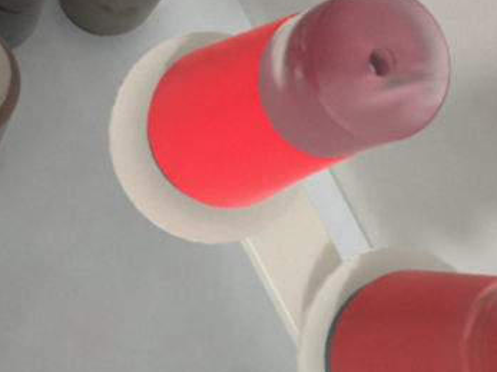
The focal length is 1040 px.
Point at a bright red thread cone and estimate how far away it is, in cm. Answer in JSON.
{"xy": [245, 119], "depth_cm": 27.4}
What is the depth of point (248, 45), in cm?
27.8
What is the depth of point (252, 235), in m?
0.350
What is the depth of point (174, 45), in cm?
35.2
